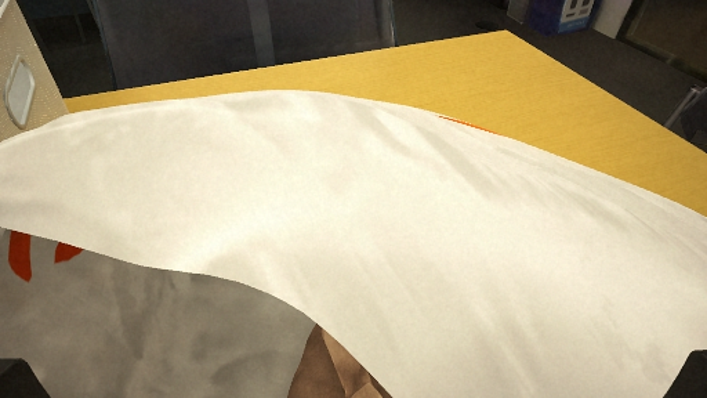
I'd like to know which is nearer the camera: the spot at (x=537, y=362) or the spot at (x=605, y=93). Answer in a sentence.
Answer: Between the spot at (x=605, y=93) and the spot at (x=537, y=362), the nearer to the camera turns out to be the spot at (x=537, y=362).
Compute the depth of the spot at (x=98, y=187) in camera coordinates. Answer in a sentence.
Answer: The distance from the camera to the spot at (x=98, y=187) is 4.0in.
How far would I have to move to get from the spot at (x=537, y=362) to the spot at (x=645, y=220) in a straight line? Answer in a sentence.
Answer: The distance of the spot at (x=537, y=362) from the spot at (x=645, y=220) is about 3.1in.
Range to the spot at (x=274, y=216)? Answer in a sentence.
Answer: The estimated depth of the spot at (x=274, y=216) from the camera is 4.4in.
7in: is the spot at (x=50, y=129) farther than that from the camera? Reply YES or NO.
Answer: NO
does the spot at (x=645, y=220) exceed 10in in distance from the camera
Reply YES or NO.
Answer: NO
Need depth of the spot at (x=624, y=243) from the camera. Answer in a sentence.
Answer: The depth of the spot at (x=624, y=243) is 5.1in.
